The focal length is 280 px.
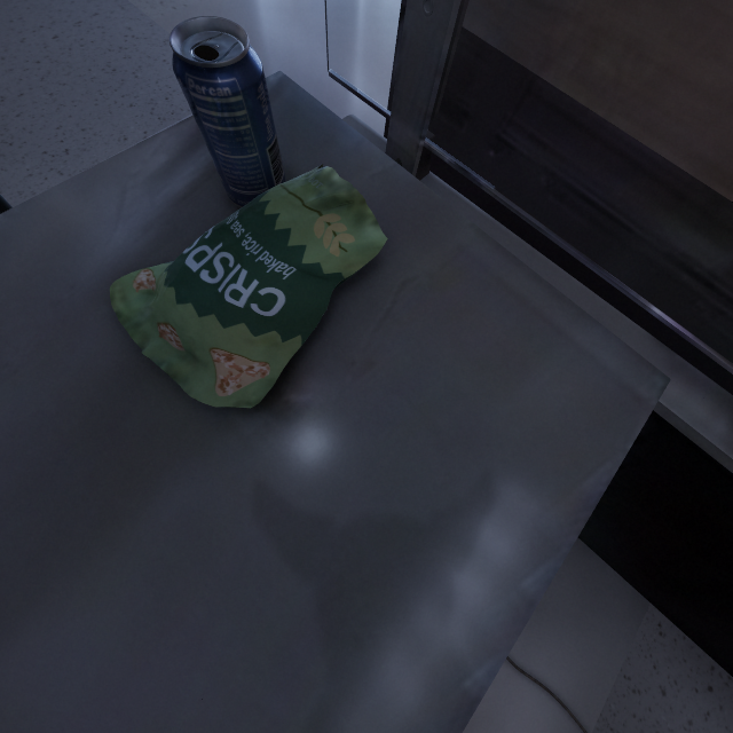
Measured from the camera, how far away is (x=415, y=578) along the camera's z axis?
0.713 feet

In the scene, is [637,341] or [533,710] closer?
[637,341]

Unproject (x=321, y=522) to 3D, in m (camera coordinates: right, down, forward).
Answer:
(-0.037, 0.126, 0.223)

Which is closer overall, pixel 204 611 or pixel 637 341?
pixel 204 611

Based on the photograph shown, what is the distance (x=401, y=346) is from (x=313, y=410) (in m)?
0.104

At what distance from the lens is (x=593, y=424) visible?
0.871 feet

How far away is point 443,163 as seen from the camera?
78.9 cm

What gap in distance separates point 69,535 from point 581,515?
1.351ft

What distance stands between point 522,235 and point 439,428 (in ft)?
2.537

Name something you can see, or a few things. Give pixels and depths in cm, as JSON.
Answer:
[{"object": "soda can", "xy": [236, 71], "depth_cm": 20.0}, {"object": "green chip bag", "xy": [288, 258], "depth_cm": 23.0}]

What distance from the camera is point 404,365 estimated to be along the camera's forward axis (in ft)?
0.875

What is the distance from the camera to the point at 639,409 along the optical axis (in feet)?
0.899

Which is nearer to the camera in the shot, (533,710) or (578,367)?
(578,367)

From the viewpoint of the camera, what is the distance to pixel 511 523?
234 millimetres

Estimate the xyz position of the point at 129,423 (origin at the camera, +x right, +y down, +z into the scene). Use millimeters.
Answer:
(-199, 48, 232)

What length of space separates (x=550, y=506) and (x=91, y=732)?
1.190 feet

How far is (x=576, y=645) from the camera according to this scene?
0.947m

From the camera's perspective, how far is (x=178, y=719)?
0.183m
